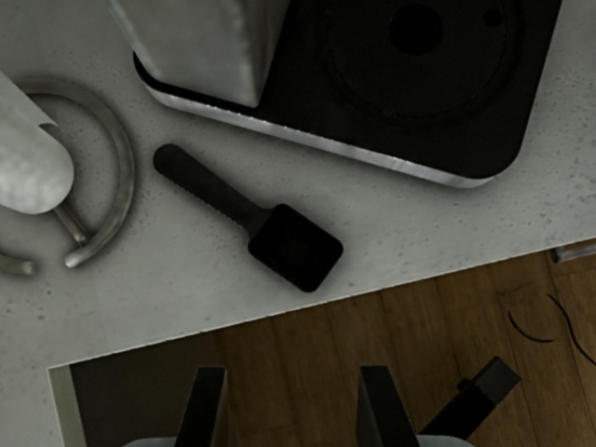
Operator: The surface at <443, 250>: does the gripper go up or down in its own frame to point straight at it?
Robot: In the gripper frame, the vertical direction toward the surface at <443, 250> is down.
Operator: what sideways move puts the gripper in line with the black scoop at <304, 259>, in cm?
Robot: Approximately 1.3 cm to the right.
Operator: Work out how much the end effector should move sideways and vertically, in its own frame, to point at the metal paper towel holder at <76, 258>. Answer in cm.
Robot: The gripper should go 14.7 cm to the left and 3.4 cm down.
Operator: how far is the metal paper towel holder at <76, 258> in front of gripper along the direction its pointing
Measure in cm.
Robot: Roughly 23.6 cm ahead of the tips.
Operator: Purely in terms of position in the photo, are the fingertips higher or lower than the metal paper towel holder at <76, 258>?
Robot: In the photo, the fingertips appear lower than the metal paper towel holder at <76, 258>.
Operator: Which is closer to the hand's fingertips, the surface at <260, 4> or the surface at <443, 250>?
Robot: The surface at <260, 4> is the closer one.
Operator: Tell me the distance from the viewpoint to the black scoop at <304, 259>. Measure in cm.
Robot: Somewhere near 36.7 cm.
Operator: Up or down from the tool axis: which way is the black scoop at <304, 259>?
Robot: Move the gripper down.
